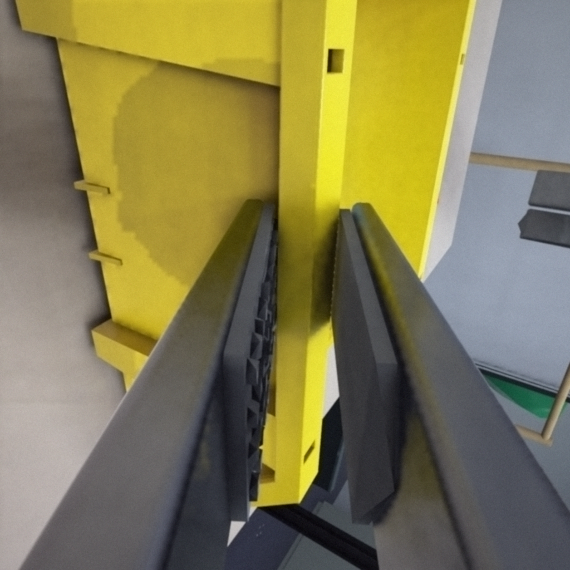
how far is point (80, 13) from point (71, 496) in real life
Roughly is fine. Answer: 0.09 m
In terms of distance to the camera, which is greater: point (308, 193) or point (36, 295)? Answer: Point (36, 295)
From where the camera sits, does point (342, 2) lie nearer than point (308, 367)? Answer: Yes
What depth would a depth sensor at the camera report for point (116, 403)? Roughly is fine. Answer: 0.16 m
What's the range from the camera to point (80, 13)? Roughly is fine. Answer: 0.08 m
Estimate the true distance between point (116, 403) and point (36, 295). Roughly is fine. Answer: 0.05 m
